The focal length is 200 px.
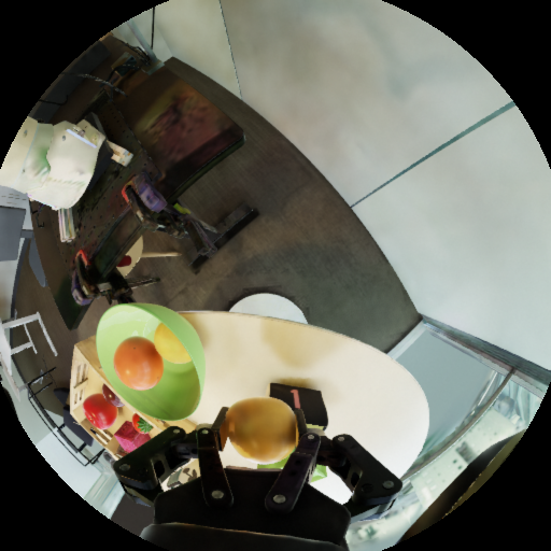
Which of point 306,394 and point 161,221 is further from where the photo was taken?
point 161,221

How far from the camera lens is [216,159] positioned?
0.28 meters

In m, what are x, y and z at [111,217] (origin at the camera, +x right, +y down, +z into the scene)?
(-0.288, -0.101, 0.266)

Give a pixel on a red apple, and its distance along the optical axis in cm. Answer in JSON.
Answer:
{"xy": [102, 412], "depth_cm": 21.7}

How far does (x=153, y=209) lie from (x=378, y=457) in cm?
64.4

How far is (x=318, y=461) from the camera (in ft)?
0.29

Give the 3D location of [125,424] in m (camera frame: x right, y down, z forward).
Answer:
(-0.317, 0.315, 0.262)

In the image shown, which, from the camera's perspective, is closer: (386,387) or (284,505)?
(284,505)

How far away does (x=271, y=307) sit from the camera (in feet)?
4.31

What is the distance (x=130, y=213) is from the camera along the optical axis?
10.94 inches

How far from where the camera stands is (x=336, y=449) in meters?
0.09

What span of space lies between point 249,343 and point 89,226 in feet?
1.21

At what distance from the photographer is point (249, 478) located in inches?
2.47

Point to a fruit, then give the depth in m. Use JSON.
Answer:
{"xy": [265, 439], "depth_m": 0.104}

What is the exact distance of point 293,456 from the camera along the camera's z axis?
75 mm

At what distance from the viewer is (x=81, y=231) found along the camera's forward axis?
0.876 feet

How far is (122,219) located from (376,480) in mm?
434

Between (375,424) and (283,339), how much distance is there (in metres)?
0.26

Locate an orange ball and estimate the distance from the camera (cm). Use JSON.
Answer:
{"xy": [143, 362], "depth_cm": 18.4}

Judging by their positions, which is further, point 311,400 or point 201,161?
point 201,161
